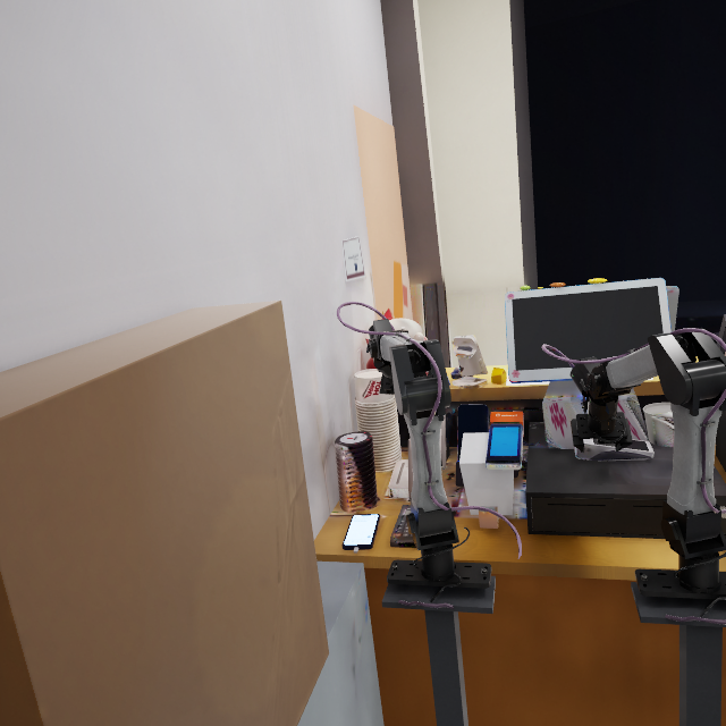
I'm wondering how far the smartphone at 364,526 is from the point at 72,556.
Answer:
103.5 cm
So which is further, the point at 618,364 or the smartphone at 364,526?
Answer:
the smartphone at 364,526
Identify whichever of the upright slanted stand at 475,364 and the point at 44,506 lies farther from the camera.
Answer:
the upright slanted stand at 475,364
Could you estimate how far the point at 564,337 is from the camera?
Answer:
152.3 cm
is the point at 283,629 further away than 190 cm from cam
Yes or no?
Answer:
no
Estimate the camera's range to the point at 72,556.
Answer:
50.8 cm
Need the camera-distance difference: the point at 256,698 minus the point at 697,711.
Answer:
-29.4 cm
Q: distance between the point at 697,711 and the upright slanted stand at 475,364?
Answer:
99.7 cm
